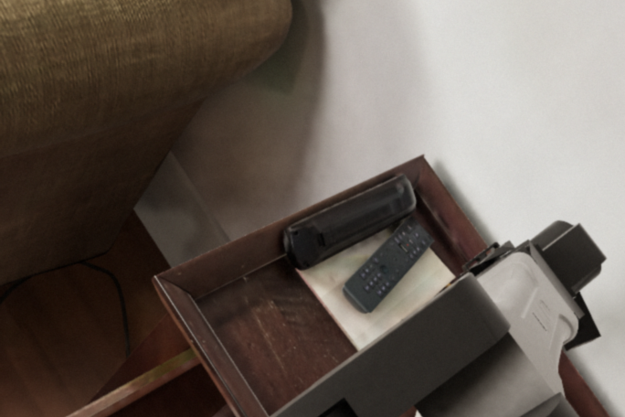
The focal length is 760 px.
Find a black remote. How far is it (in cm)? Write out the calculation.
Location: (365, 299)
Edges: (373, 253), (401, 278)
Span in pixels = √((401 - 373)² + (278 - 253)²) = 38 px
Real span ≈ 4.3 cm
Distance from the camera = focal length × real span / span in pixels = 760 × 4.3 / 38 = 86.0 cm
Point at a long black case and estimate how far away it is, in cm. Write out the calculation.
Location: (311, 251)
Edges: (340, 202), (360, 242)
Span in pixels = √((360 - 340)² + (242 - 202)²) = 45 px
Real span ≈ 5.1 cm
Distance from the camera = focal length × real span / span in pixels = 760 × 5.1 / 45 = 86.1 cm
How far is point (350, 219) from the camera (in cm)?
83.3
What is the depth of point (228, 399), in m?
0.675
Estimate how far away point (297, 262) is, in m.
0.797
